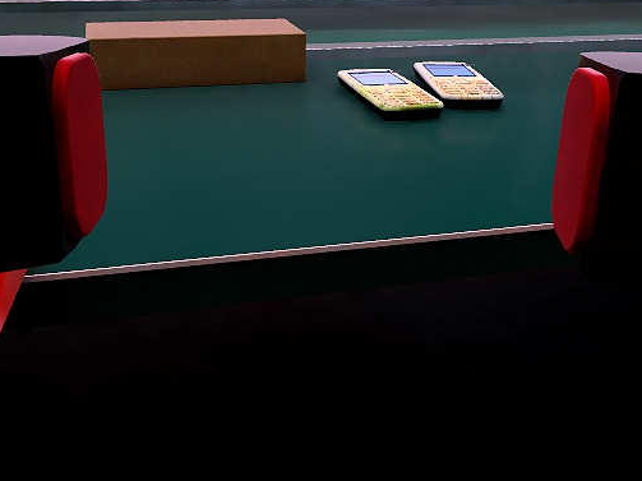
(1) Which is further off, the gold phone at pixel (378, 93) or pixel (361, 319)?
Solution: Pixel (361, 319)
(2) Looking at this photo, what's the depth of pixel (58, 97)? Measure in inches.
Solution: 5.1 inches
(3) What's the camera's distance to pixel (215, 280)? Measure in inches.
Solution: 14.2 inches
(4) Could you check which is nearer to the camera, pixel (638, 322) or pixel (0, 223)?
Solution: Pixel (0, 223)
